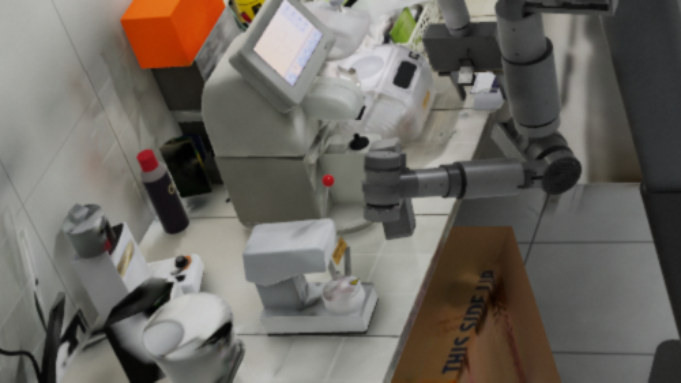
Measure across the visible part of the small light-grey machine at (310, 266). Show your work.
Actual size ~ 17.6 cm
Edges: (256, 288), (349, 252)
Size in the image = sqrt((349 - 256)**2 + (288 - 252)**2) = 100 px
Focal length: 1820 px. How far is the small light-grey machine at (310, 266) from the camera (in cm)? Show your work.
Distance from the camera = focal length * actual size / size in the image = 1820 * 17.6 / 100 = 320.3 cm
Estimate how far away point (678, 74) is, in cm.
316.8
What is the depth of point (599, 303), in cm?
425.4
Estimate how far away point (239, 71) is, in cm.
309.7
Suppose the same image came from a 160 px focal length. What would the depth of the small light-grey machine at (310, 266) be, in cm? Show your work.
Distance from the camera = focal length * actual size / size in the image = 160 * 17.6 / 100 = 28.2 cm
